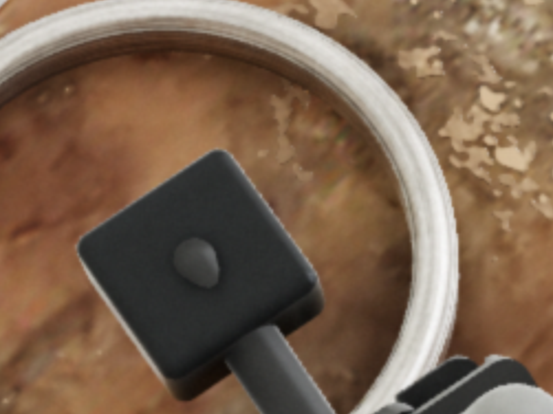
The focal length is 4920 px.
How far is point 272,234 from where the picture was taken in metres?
1.11

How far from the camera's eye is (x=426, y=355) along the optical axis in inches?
52.88

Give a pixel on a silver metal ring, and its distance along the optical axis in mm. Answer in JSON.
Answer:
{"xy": [234, 36], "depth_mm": 1389}

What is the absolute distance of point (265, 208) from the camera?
1116 mm

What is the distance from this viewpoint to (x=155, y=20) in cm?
138.9

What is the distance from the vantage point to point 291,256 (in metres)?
1.11

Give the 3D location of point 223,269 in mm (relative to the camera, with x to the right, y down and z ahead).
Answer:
(-12, 14, 1111)

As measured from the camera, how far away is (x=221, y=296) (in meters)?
1.11

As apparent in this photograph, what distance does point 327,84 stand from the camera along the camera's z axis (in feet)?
4.53

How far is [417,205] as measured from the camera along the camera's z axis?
136.0cm
